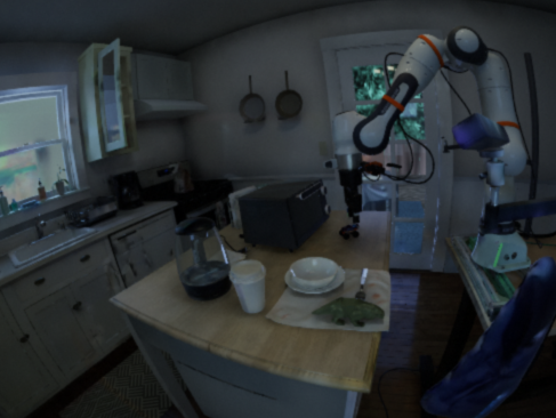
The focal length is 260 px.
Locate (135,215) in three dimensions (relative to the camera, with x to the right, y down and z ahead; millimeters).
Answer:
(-1060, 48, 1737)

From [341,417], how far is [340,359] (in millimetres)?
182

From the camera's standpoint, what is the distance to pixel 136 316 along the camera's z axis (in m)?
0.622

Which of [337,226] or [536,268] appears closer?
[536,268]

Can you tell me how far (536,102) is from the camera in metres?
0.612

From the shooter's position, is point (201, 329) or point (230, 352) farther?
point (201, 329)

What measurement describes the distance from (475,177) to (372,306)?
1.983 m

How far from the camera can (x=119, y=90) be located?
1.467 meters

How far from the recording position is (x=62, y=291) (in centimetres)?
114.3

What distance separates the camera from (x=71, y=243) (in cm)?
123.3

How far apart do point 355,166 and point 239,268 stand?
45.3 cm

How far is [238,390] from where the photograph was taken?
0.560 m

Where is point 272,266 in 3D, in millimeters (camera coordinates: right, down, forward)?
(-19, 191, 848)

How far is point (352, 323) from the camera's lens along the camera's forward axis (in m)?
0.530

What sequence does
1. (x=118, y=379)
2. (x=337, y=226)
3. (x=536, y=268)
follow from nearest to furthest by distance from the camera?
1. (x=536, y=268)
2. (x=337, y=226)
3. (x=118, y=379)

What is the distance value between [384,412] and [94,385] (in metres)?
1.778

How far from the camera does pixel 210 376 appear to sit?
1.953 ft
